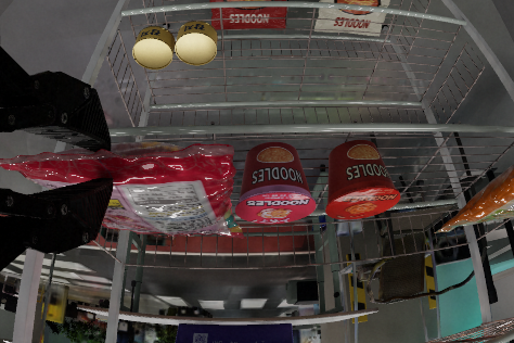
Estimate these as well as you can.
Query: How far does the camera sit from the pink snack bag near (190, 203)?
Result: 216 mm
Query: The red container near (269, 199) — how wide is it in reality?
Result: 73 mm
Query: would the gold tin near (194, 41) be more than 42 mm across
Return a boolean.
Result: true
Query: How far from the camera would you say the gold tin near (194, 41) is?
Result: 521 mm
Query: Give an estimate of the distance between the red container near (269, 199) and the gold tin near (194, 41).
Result: 323 mm
